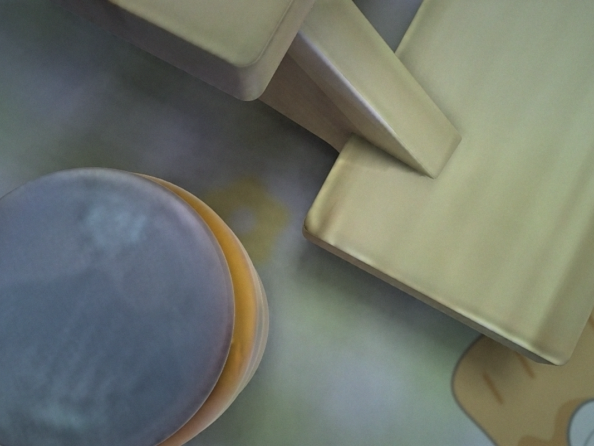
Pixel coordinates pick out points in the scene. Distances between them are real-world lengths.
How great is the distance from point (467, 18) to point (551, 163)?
47mm

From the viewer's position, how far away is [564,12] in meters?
0.185

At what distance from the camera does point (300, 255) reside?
0.711 ft

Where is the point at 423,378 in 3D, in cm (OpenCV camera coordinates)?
(4.1, 5.0, 21.1)

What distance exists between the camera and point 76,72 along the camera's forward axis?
22.6 centimetres

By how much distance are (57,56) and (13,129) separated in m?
0.029

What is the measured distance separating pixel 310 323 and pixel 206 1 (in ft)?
0.459

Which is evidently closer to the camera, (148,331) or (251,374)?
(148,331)

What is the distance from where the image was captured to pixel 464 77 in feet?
0.595

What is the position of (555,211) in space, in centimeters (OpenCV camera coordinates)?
(6.9, -0.3, 17.6)

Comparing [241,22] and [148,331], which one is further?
[148,331]

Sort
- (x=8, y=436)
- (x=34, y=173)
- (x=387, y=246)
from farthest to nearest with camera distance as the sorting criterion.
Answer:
(x=34, y=173) → (x=387, y=246) → (x=8, y=436)

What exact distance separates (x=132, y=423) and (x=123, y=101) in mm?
134

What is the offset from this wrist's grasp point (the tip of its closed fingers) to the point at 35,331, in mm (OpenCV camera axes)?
(-54, -1, 49)

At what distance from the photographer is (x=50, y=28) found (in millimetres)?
229

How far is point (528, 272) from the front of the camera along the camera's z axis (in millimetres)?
173

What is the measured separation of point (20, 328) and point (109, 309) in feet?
0.055

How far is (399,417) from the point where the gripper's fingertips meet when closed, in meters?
0.143

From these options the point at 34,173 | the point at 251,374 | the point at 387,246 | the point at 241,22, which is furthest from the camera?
the point at 34,173

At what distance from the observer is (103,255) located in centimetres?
12.5

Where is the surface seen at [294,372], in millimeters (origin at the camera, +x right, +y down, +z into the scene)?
(-1, 48, 210)

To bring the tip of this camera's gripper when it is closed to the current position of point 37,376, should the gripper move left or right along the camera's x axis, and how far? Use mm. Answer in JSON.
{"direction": "left", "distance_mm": 53}

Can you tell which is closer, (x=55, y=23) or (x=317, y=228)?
(x=317, y=228)

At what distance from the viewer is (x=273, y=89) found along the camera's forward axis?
18.4cm

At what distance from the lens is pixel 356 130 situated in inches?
6.89

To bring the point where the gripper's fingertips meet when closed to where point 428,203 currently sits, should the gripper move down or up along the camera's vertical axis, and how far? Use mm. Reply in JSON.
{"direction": "up", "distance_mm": 27}

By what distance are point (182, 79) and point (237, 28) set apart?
143 millimetres
